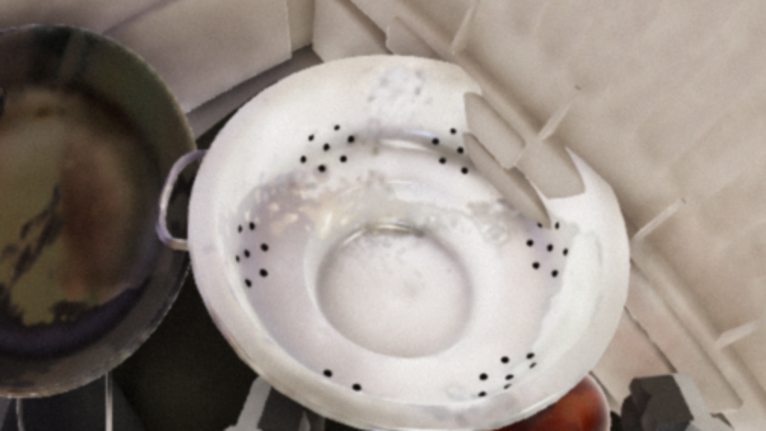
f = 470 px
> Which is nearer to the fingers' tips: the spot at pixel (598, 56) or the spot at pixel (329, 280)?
The spot at pixel (329, 280)
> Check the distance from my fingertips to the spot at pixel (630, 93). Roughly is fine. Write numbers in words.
Three inches
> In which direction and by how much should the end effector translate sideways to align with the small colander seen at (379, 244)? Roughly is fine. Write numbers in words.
Left one inch
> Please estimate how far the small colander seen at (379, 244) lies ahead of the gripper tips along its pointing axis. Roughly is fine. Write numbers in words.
Two inches
